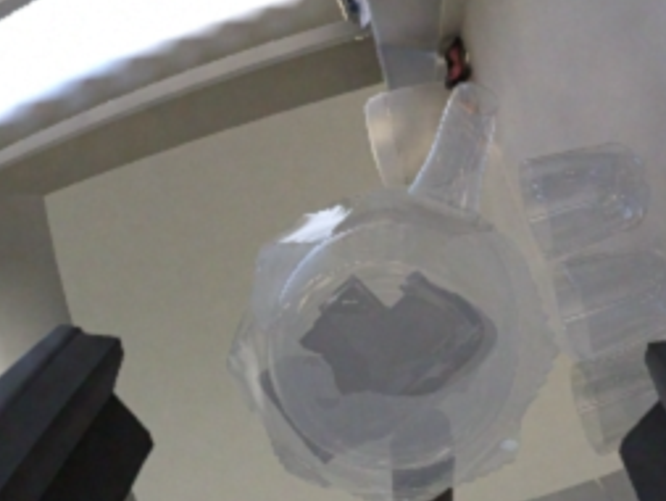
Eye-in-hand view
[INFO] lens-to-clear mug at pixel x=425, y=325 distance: 0.094m.
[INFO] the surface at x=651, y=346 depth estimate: 0.063m.
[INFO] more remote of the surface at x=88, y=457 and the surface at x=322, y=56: The surface at x=322, y=56.
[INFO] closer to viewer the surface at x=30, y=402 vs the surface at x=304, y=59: The surface at x=30, y=402.
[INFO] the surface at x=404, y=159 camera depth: 1.171m.
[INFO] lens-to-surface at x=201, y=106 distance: 1.660m.
